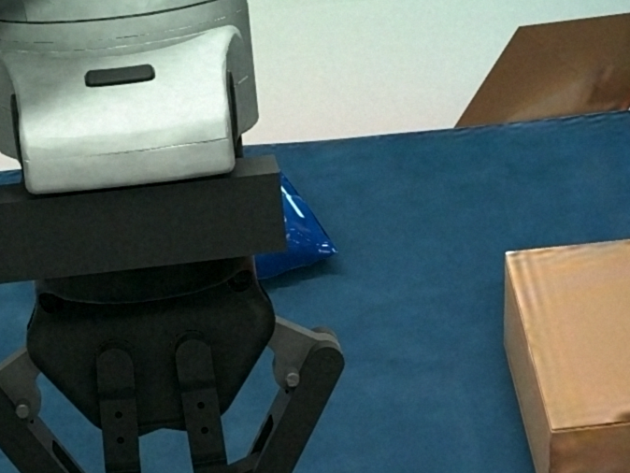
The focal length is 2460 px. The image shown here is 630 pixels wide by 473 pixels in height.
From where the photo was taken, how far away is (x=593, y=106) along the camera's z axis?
6.772ft

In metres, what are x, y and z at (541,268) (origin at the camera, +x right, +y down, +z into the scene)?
(0.101, 0.014, 1.100)

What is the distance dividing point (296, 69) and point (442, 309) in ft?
4.46

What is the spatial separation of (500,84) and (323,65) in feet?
1.16

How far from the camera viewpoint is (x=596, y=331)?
42.03 inches

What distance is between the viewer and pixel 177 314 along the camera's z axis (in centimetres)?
82.4

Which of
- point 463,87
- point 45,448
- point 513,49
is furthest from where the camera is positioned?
point 463,87

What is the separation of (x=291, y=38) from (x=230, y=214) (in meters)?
1.81

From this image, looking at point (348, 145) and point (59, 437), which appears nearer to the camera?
point (59, 437)

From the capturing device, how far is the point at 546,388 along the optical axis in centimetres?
104.2

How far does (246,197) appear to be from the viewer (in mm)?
748

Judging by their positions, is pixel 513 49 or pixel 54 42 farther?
pixel 513 49

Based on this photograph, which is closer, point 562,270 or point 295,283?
point 562,270

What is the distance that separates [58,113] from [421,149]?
0.54m

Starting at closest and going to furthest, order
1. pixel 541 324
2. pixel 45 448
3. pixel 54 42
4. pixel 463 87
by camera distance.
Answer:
pixel 54 42 < pixel 45 448 < pixel 541 324 < pixel 463 87

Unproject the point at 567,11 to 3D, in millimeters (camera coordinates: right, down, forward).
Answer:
(263, -234, 2564)

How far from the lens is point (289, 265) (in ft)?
3.87

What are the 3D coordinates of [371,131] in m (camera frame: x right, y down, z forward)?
(0.056, -0.104, 2.426)

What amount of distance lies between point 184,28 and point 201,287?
0.09 meters

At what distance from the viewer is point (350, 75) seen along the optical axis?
8.188 ft

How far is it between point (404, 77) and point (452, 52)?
6.4cm

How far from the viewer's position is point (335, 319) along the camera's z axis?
1.16 metres

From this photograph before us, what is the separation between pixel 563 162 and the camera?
124.6 centimetres
